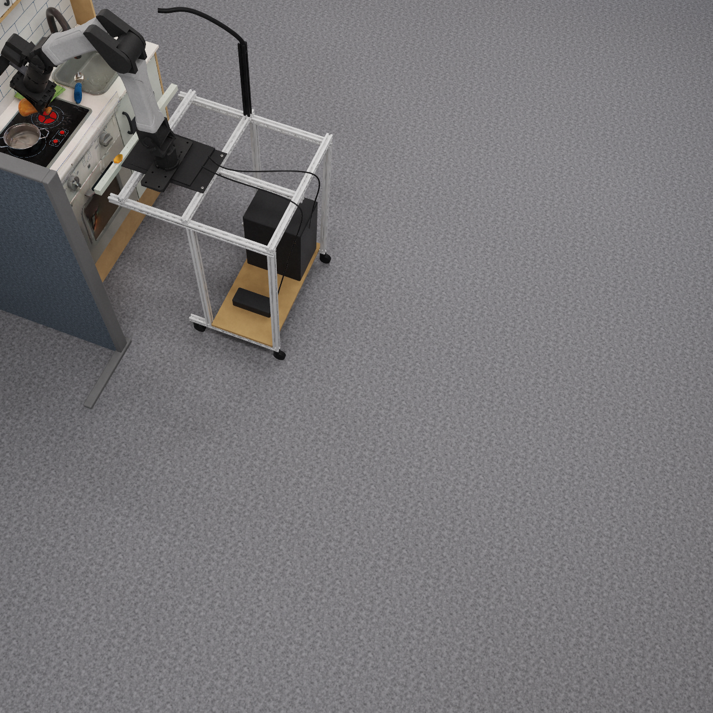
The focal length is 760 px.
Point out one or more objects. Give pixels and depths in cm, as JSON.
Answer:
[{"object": "pan", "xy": [16, 136], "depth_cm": 218.4}]

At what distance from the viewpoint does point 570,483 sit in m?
2.480

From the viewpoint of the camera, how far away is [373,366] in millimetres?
2637

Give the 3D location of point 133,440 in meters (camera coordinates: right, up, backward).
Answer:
(-0.722, -0.272, -2.449)

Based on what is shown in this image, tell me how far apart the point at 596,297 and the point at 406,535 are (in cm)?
118.0

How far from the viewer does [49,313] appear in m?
2.507

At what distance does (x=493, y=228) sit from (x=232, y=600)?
1.687m

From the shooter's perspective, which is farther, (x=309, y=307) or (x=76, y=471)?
(x=309, y=307)

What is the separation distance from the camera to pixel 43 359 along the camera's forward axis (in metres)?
2.565

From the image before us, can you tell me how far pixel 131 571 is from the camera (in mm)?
2254

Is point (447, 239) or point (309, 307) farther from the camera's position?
point (447, 239)

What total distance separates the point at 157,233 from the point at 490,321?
1286mm

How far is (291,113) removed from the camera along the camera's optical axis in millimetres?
3177

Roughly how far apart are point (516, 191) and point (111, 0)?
6.676 ft

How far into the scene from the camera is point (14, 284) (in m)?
2.409

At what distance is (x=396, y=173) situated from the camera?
3.061m

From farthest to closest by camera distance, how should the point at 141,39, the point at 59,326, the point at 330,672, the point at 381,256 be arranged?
1. the point at 381,256
2. the point at 59,326
3. the point at 330,672
4. the point at 141,39

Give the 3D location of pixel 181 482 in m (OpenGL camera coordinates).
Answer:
(-0.553, -0.398, -2.394)
